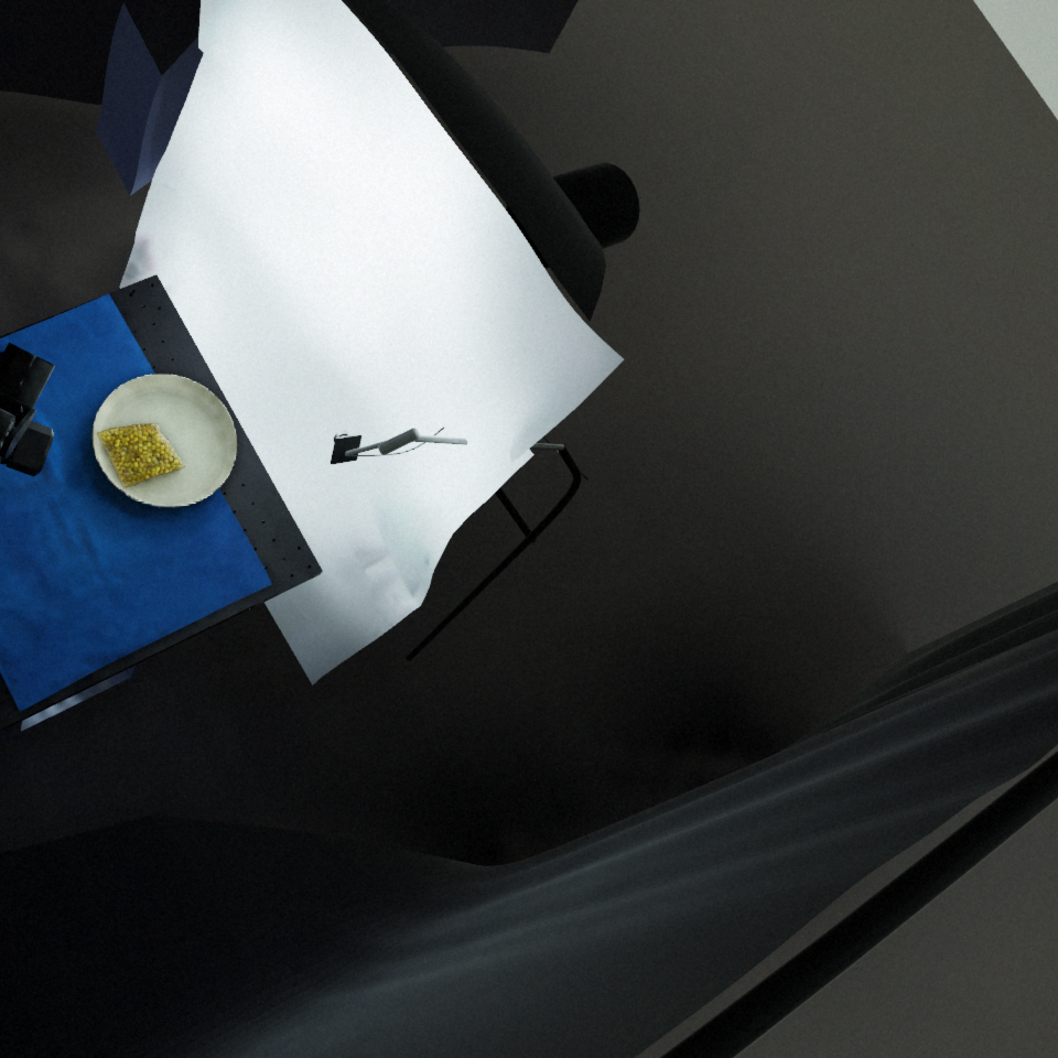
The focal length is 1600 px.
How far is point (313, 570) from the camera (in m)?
2.219
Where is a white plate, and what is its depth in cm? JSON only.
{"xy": [160, 400], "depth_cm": 224.2}
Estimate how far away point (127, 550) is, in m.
2.160
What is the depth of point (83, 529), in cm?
215.5
